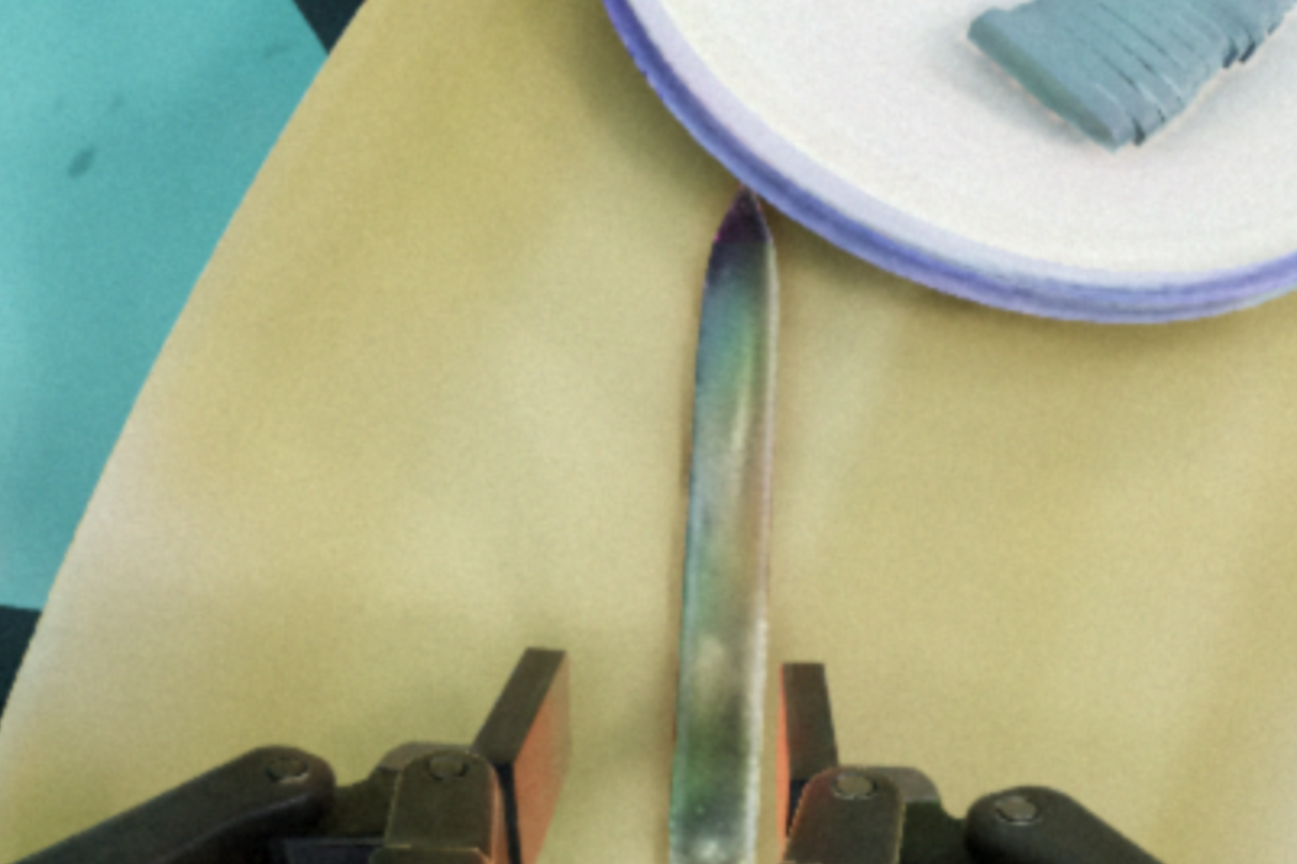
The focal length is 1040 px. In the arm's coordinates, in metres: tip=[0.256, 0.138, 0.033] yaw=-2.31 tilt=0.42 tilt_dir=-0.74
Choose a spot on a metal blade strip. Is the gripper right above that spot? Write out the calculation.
Metal blade strip: pixel (732, 279)
Spot straight below the gripper: (680, 705)
Gap right in the image ≈ 0.007 m
Gap up in the image ≈ 0.078 m
Image right, in the arm's axes = (cos(yaw), sin(yaw)) = (cos(-2.31), sin(-2.31)) = (-0.674, -0.739)
Image up, in the arm's axes = (-sin(yaw), cos(yaw)) = (0.739, -0.674)
Move = gap right * image right + gap up * image up = 0.007 * (-0.674, -0.739) + 0.078 * (0.739, -0.674) = (0.053, -0.058) m
Goal = tip + move = (0.256, 0.138) + (0.053, -0.058) = (0.309, 0.080) m
Distance to move = sqrt(0.053^2 + (-0.058)^2) = 0.079 m
Lined up (within 0.02 m)? 0.079 >= 0.02, so no
